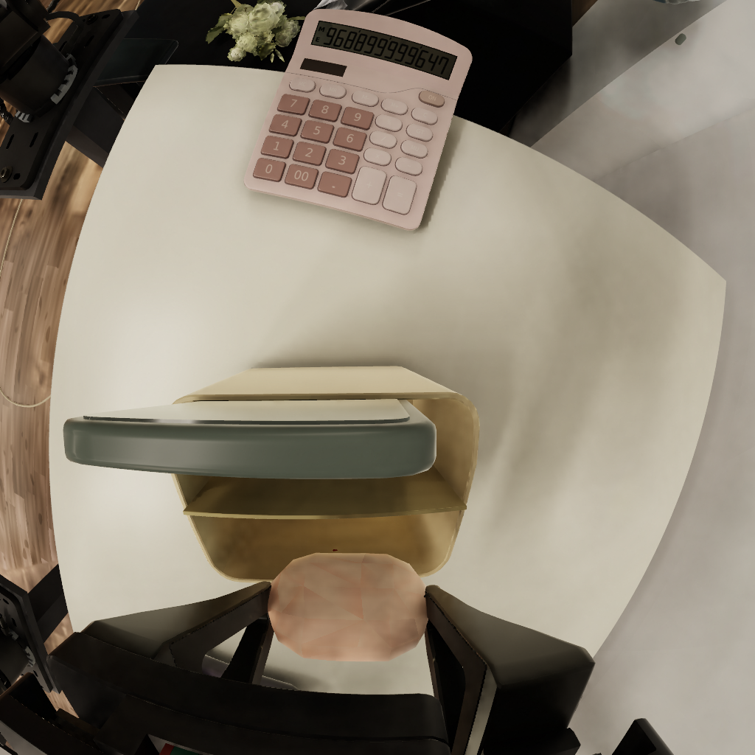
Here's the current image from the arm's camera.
**Question:** Distance the end effector must still advance to draw level with the pink calculator? Give it in centimeters. Number only.
**Answer:** 9.1

**Question:** Am I to the right of the pink calculator, meaning I should slide left? (yes/no)
**Answer:** no

**Question:** As viewed from the wrist camera, by how much is the pink calculator above or below the gripper's line? Give it in centimeters.
**Answer:** up 23.4

